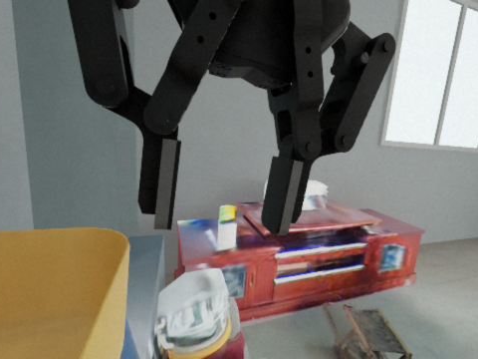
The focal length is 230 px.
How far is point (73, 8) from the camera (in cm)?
7.2
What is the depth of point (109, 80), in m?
0.08
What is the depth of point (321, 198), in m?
1.55
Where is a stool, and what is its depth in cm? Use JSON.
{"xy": [378, 337], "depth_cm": 95.0}
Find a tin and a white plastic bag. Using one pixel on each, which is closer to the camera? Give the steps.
Tin: pixel (230, 222), depth ~ 113.4 cm
White plastic bag: pixel (184, 315), depth ~ 70.6 cm
Comparison: 70.6 < 113.4
Closer: white plastic bag
